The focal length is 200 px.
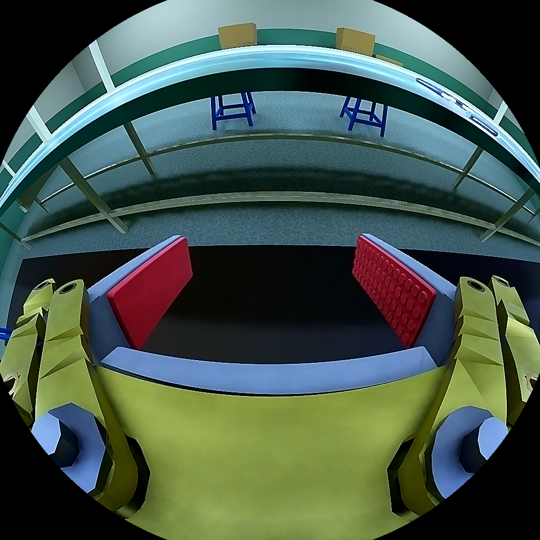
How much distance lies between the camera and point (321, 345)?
709 mm

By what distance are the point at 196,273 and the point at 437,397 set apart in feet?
2.984

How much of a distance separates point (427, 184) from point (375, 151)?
49.1 centimetres

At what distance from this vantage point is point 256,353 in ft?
2.324

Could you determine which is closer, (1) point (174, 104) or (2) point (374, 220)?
(1) point (174, 104)

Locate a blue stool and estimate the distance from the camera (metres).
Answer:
[248,110], 1.264 metres

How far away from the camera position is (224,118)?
4.347ft

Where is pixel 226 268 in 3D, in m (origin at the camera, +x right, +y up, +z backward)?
(-0.190, 0.006, -0.857)

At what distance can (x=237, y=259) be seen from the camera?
0.874m

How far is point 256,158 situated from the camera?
46.50 inches

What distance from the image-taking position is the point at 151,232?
38.34 inches

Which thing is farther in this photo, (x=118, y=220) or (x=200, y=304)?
(x=118, y=220)

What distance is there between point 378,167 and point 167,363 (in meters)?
1.554

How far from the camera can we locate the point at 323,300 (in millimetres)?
781

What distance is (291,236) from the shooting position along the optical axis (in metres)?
0.915

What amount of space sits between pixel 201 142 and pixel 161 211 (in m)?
0.498

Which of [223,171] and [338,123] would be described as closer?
[223,171]

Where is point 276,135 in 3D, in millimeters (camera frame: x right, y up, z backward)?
(36, 798, -998)
